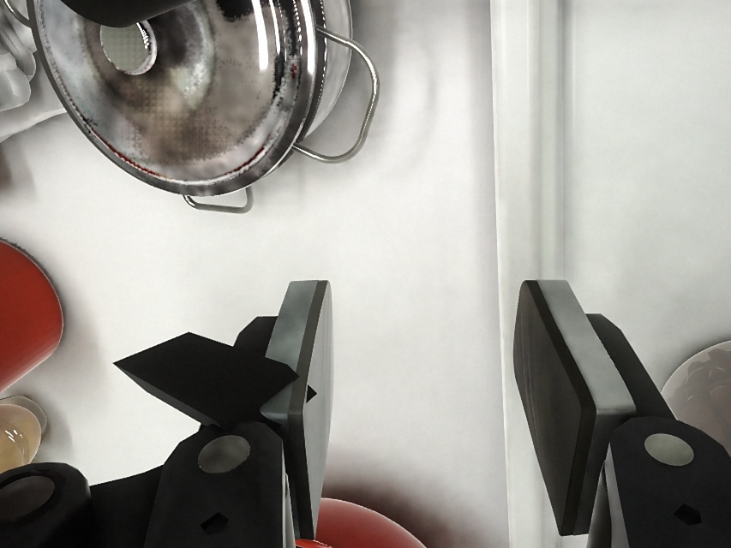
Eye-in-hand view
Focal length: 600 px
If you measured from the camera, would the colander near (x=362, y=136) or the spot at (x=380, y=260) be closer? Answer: colander near (x=362, y=136)
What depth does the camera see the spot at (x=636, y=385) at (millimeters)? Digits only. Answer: 81
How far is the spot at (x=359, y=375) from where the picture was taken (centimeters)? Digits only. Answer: 26.8
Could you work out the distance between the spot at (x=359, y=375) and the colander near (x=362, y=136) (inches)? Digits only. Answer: 4.9
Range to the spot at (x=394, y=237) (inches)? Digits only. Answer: 9.2
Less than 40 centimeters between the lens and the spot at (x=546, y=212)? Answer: Yes.
